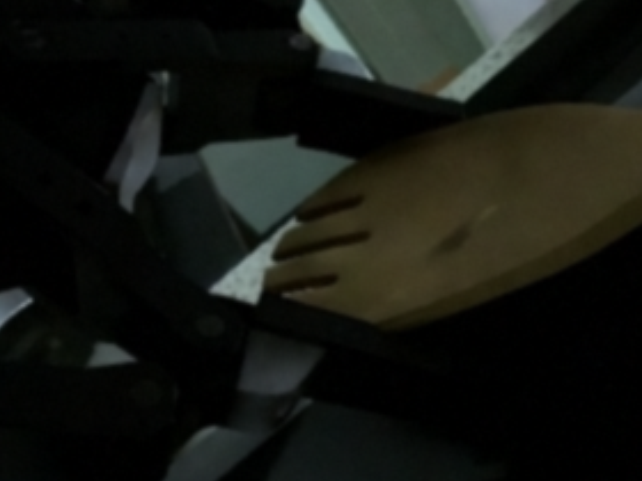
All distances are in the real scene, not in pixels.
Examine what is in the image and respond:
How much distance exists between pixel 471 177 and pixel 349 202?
0.04 metres

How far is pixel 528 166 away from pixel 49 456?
0.10 metres

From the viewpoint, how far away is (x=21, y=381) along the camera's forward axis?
0.15m

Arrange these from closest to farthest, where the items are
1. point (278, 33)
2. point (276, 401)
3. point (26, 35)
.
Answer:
1. point (276, 401)
2. point (26, 35)
3. point (278, 33)

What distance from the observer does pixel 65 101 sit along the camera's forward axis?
0.18 m

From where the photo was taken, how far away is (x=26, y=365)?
14.8 centimetres

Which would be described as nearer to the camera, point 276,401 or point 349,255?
point 276,401

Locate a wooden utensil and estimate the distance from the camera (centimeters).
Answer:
(425, 191), 19.4 centimeters

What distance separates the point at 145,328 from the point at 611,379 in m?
0.09

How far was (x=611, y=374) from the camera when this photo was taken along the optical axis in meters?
0.17

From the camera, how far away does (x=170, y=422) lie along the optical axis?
0.486 ft

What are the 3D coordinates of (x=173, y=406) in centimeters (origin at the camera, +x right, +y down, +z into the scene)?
(-2.4, 2.8, 14.9)

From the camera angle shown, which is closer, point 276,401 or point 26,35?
point 276,401

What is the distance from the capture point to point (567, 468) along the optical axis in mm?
167

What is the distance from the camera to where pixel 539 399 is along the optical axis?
0.18 meters

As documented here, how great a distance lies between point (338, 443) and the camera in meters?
0.20

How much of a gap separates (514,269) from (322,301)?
0.149 ft

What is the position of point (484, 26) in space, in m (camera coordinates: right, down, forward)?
(0.202, -0.264, 1.057)
